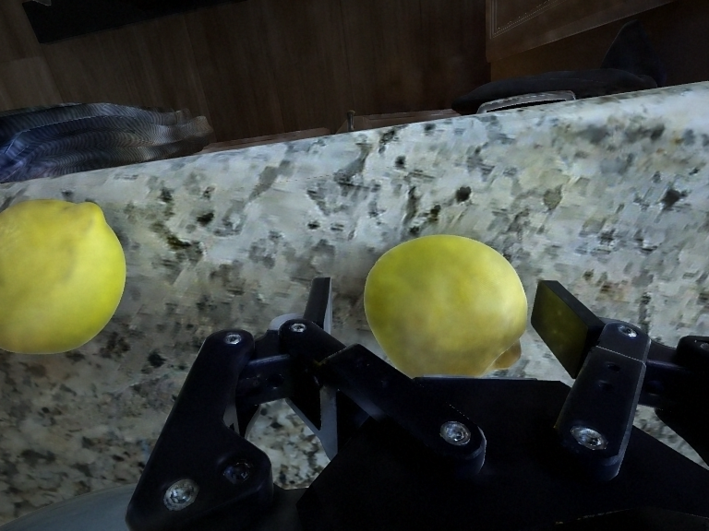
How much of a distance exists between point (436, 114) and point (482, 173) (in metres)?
0.753

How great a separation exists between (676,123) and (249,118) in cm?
100.8

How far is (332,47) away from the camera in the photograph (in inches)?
37.28

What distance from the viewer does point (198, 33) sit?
94.0cm

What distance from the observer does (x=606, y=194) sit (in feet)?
0.561

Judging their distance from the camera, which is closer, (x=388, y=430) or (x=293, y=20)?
(x=388, y=430)

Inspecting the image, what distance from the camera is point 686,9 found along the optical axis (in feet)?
1.136

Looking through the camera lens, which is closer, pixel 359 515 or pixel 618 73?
pixel 359 515

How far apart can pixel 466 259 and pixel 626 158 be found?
9.3cm

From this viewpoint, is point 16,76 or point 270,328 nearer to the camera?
point 270,328

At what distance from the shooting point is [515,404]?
8.9cm

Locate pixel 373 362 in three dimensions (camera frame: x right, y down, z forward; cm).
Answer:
(0.5, 2.4, 9.2)

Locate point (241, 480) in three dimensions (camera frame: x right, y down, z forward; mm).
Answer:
(-20, 39, 68)

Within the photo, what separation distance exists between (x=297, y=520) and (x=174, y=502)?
2.2 centimetres

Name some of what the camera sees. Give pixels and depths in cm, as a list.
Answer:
- yellow lemon (465, 299): 13.0 cm

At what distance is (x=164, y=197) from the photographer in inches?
6.87

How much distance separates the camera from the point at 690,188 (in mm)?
169

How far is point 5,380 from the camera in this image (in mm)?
217
